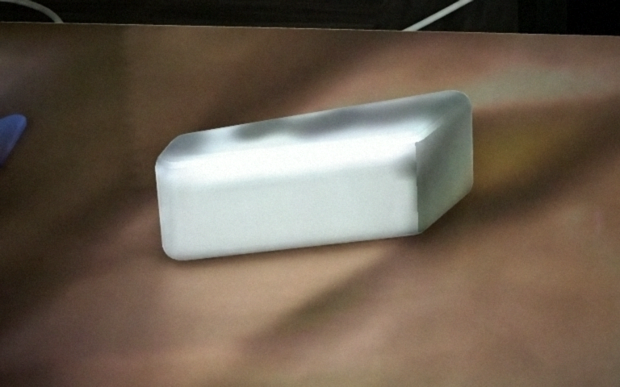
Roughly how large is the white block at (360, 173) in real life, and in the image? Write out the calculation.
Real span ≈ 8.1 cm
Edge pixels: (159, 207), (473, 155)
Span in pixels = sqrt((473 - 159)^2 + (207 - 155)^2) = 318 px
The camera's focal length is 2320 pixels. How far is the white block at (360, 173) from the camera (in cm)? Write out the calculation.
Depth = focal length * real span / span in pixels = 2320 * 8.1 / 318 = 59.1 cm
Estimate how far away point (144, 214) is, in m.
0.59
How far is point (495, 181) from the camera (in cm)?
59.8
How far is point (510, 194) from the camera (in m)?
0.59
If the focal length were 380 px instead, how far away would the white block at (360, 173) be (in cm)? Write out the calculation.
Depth = focal length * real span / span in pixels = 380 * 8.1 / 318 = 9.7 cm
